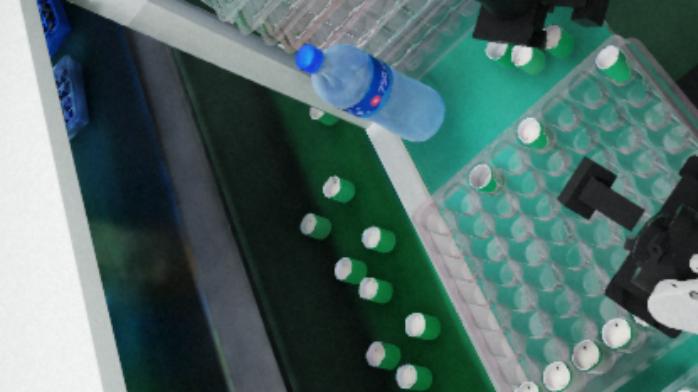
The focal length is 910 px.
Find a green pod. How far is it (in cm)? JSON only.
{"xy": [557, 49], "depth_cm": 106.8}
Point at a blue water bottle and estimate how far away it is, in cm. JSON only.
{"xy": [360, 83], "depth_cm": 106.0}
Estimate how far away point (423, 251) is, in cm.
117.1
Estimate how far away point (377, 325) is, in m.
1.188
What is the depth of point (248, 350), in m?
1.314
